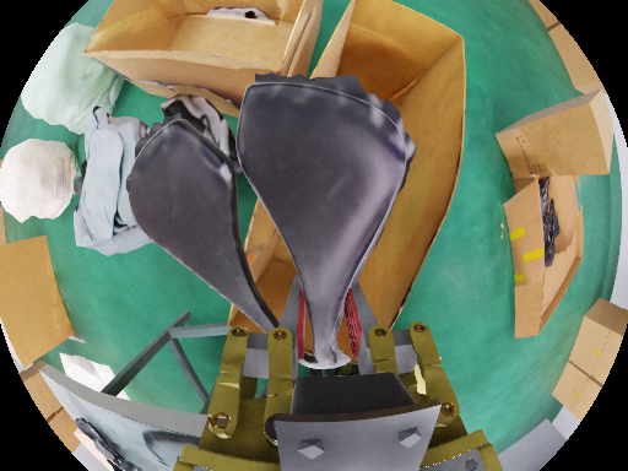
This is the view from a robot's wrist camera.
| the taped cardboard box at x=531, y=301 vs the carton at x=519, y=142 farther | The taped cardboard box |
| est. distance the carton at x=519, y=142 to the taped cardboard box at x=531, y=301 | 91 cm |
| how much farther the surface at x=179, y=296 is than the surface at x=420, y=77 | 40 cm |
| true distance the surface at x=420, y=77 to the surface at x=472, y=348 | 147 cm |
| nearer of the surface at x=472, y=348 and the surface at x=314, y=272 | The surface at x=314, y=272 |
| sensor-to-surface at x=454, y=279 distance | 96 cm |
